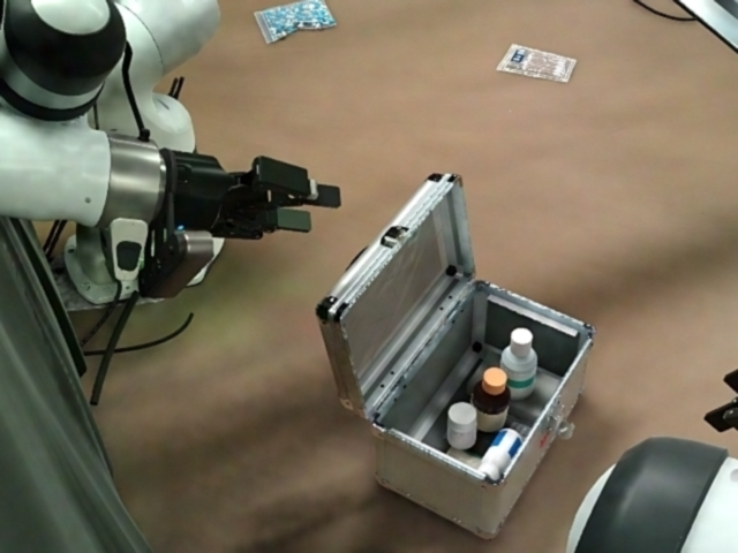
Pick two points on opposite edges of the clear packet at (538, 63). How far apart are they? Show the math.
Physical size ≈ 11.5 cm
Edges: (505, 57), (571, 70)
Size in pixels = sqrt((571 - 505)^2 + (70 - 57)^2) = 67 px
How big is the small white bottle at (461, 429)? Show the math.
Physical size ≈ 5.6 cm
Edges: (461, 402), (461, 449)
Size in pixels = 449 - 402 = 47 px
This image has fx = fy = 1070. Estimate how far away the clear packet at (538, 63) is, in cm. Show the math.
Distance = focal length * physical size / size in pixels = 1070 * 11.5 / 67 = 183.7 cm
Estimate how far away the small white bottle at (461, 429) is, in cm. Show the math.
Distance = focal length * physical size / size in pixels = 1070 * 5.6 / 47 = 127.5 cm
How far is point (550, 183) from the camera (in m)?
1.599
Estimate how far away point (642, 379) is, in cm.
134.5
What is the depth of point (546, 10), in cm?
191.3
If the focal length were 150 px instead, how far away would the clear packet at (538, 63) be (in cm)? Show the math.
Distance = focal length * physical size / size in pixels = 150 * 11.5 / 67 = 25.7 cm
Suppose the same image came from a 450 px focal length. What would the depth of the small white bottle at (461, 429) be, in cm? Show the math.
Distance = focal length * physical size / size in pixels = 450 * 5.6 / 47 = 53.6 cm
